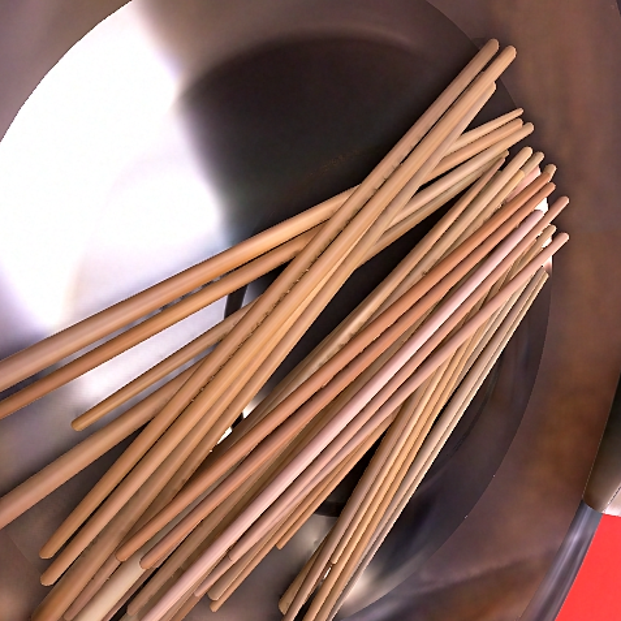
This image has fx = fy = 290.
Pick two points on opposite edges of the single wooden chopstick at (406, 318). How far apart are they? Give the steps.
Real size: about 25.9 cm
Endpoints: (140, 566), (553, 183)
Size in pixels = sqrt((553 - 140)^2 + (566 - 183)^2) = 563 px
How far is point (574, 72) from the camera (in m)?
0.154
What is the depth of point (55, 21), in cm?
6.7
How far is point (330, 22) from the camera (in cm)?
11.1
